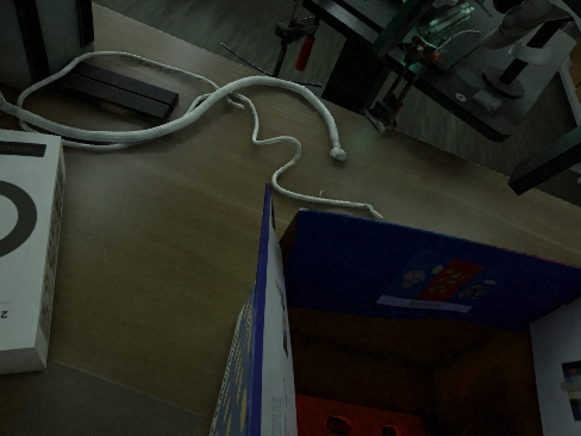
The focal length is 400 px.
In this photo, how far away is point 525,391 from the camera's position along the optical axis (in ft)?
1.10

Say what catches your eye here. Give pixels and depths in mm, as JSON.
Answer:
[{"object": "black bar", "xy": [119, 89], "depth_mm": 560}, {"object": "thin white cord", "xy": [354, 204], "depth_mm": 577}, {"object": "translucent grey sheet", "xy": [127, 431], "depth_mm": 347}, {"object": "stand", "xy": [506, 83], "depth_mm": 726}]

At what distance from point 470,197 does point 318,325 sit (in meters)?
0.40

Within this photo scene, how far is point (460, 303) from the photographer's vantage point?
0.32 metres

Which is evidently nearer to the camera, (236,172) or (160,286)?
(160,286)

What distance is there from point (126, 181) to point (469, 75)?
0.61 metres

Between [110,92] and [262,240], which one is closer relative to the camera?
[262,240]

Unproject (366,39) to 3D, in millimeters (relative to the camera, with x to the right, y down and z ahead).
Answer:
(130, -306, 691)

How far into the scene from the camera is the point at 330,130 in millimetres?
658

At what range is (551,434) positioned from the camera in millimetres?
279

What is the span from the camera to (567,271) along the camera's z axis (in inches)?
11.76

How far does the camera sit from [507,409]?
34.7cm

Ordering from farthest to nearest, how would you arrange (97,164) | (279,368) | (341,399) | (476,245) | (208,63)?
1. (208,63)
2. (97,164)
3. (341,399)
4. (476,245)
5. (279,368)

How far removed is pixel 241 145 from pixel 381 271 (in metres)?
0.36

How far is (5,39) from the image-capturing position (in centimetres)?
46.9

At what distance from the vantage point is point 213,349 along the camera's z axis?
411 mm

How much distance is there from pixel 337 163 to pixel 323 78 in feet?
5.00

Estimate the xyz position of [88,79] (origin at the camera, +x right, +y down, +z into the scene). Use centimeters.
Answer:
(-28.0, -19.3, 55.5)
